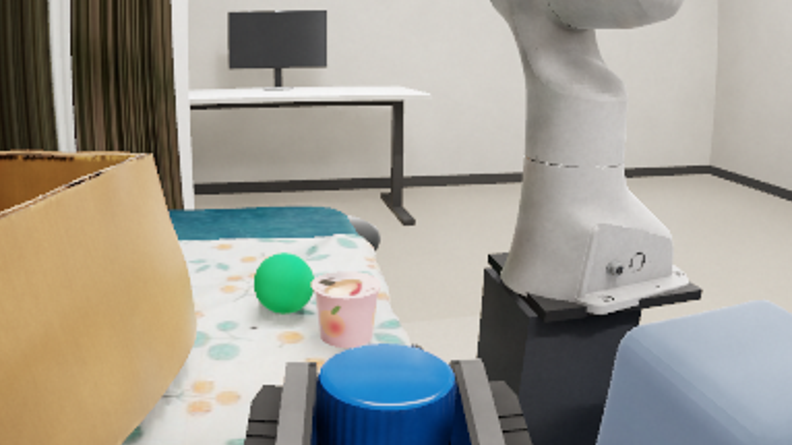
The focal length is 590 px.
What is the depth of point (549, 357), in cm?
56.4
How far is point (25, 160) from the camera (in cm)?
46.5
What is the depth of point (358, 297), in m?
0.480
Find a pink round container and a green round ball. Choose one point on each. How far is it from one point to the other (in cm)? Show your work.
Pink round container: at (356, 297), depth ≈ 48.0 cm
Green round ball: at (278, 272), depth ≈ 53.9 cm
Difference across the image ≈ 7.3 cm
Depth difference = 53.9 - 48.0 = 5.9 cm
Distance = √(difference across the image² + depth difference²) = √(7.3² + 5.9²) = 9.4 cm
